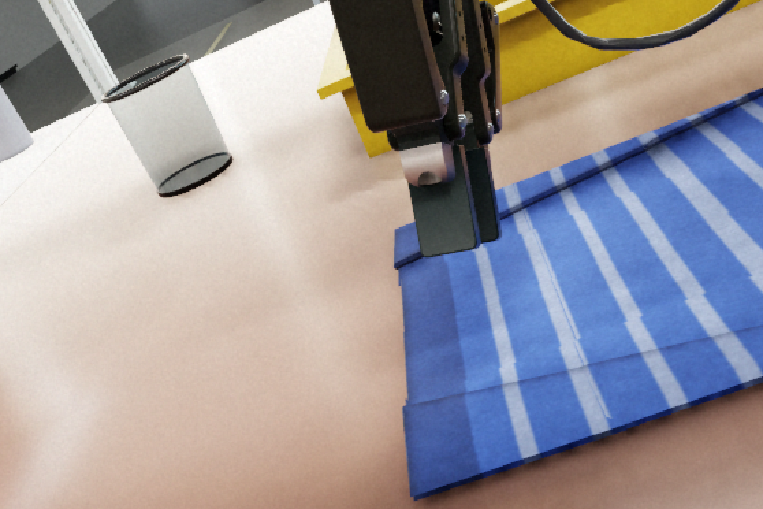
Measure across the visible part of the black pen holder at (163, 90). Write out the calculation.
Physical size ≈ 7.8 cm
Edges: (132, 147), (209, 109)
Apparent size = √((209 − 132)² + (147 − 109)²) = 86 px
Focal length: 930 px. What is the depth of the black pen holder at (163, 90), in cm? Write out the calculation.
Depth = focal length × physical size ÷ apparent size = 930 × 7.8 ÷ 86 = 84.3 cm
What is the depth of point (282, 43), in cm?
135.0
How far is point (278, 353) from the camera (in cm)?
50.2
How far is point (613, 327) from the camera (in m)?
0.381
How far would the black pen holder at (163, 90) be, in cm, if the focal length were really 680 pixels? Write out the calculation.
Depth = focal length × physical size ÷ apparent size = 680 × 7.8 ÷ 86 = 61.7 cm
